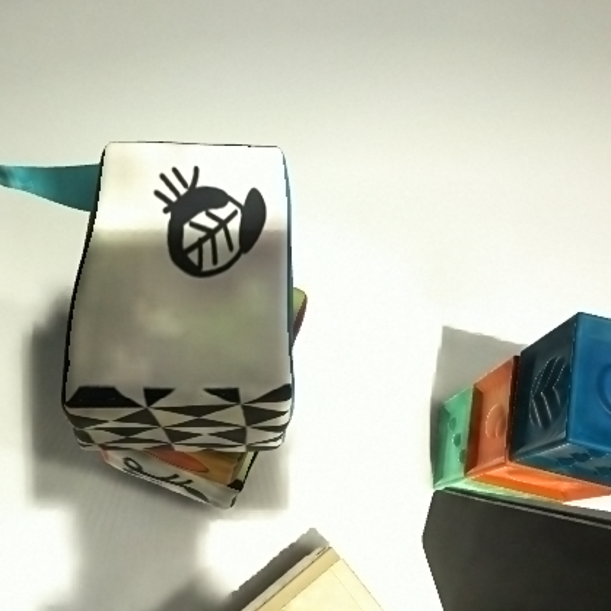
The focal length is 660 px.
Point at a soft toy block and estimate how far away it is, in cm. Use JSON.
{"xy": [199, 236], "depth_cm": 18.9}
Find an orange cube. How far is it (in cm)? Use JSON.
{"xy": [499, 407], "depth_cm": 32.6}
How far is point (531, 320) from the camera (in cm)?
43.3
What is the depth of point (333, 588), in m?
0.330
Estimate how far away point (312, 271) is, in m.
0.445
